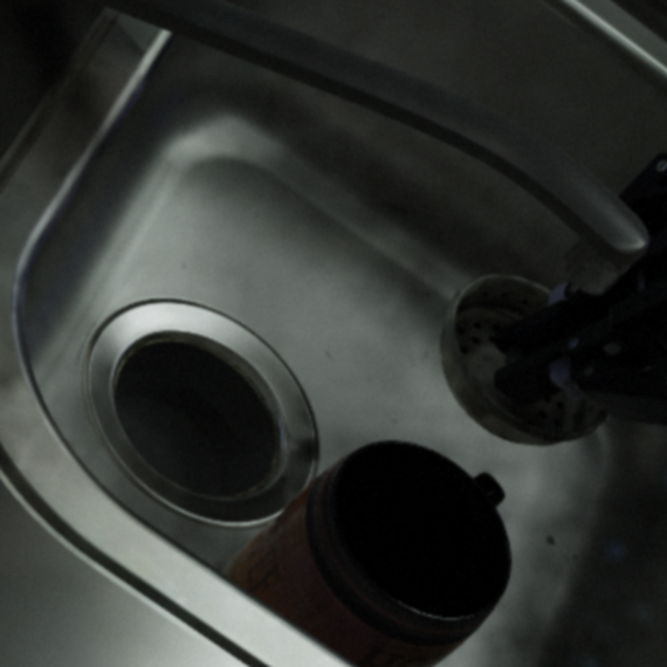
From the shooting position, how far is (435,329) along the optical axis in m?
1.41

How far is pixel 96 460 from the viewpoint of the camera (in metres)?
1.25

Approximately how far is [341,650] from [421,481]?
90 millimetres

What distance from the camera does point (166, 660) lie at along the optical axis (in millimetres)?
1019

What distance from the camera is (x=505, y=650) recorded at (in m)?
1.31

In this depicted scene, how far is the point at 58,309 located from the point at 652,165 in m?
0.27

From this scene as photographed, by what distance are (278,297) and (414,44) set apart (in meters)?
0.14

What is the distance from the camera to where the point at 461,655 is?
1298mm

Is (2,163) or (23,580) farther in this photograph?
(2,163)

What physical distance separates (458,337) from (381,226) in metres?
0.19

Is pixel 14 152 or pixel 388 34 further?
pixel 388 34

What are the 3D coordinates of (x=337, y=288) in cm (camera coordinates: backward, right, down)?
(-138.6, 0.2, -2.1)

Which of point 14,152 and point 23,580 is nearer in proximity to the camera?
point 23,580

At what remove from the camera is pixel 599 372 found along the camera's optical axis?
46.12 inches

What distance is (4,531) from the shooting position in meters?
1.01

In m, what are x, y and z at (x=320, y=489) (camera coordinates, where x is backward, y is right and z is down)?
(-1.172, -0.005, 0.063)

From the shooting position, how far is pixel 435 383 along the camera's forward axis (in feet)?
4.55
